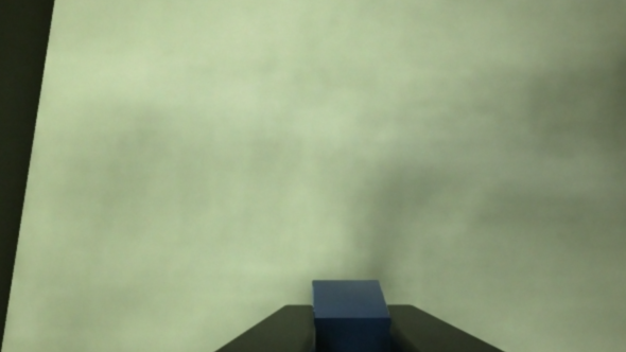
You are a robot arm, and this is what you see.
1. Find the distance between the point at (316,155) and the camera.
113 mm
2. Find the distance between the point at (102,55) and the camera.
118 mm
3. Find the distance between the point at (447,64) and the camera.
117 mm
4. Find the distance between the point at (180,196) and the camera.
111 mm
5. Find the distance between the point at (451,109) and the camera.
115 mm
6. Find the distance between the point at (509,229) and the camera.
109 mm
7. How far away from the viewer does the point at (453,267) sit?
107 mm
